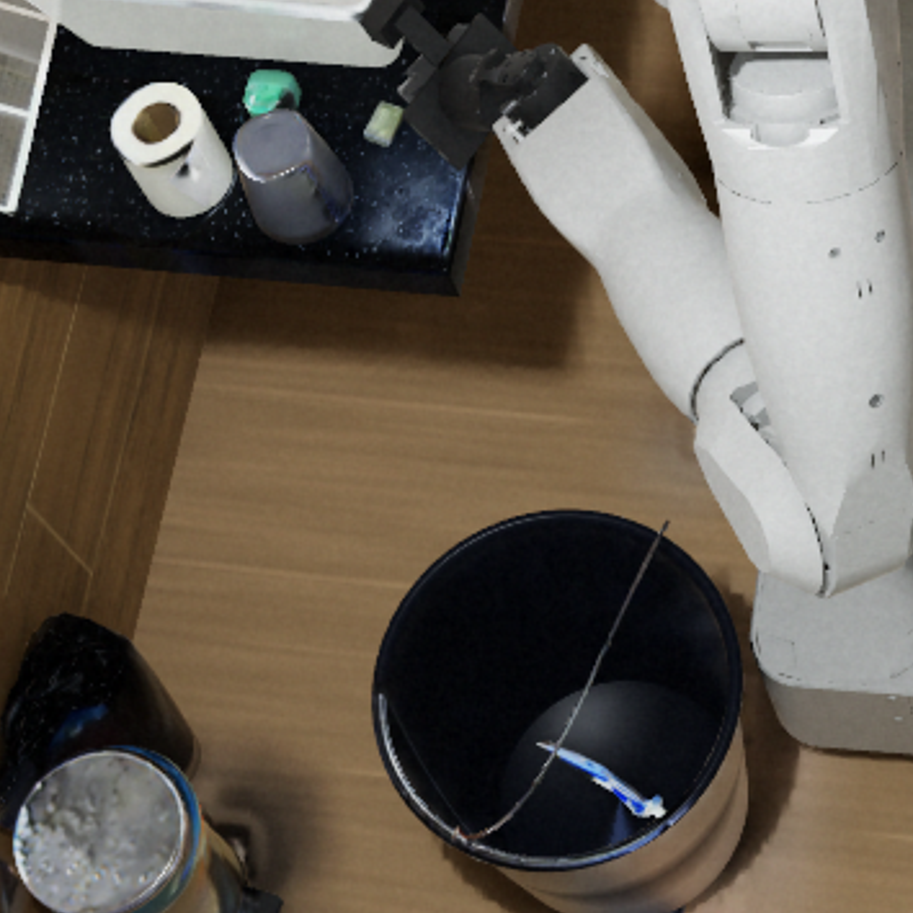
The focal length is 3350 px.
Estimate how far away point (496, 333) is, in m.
3.558
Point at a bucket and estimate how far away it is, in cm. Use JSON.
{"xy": [571, 589], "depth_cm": 319.3}
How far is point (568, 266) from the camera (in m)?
3.579
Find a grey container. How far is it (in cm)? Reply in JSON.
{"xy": [303, 181], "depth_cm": 265.0}
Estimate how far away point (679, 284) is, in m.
2.250
